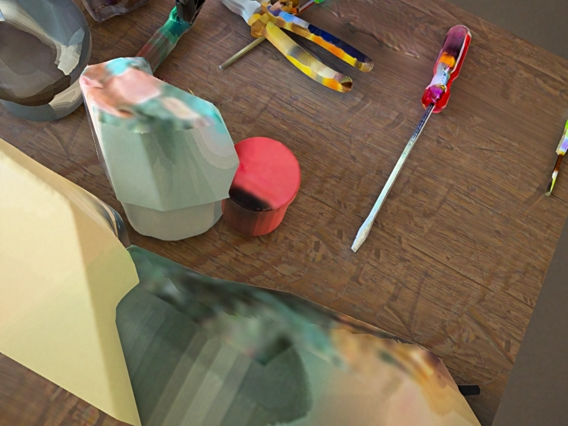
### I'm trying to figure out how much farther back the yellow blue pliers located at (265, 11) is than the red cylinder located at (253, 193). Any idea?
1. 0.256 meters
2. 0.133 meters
2

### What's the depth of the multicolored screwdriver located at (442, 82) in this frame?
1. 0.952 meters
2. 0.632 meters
2

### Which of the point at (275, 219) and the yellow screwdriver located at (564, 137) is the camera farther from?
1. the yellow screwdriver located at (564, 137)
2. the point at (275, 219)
1

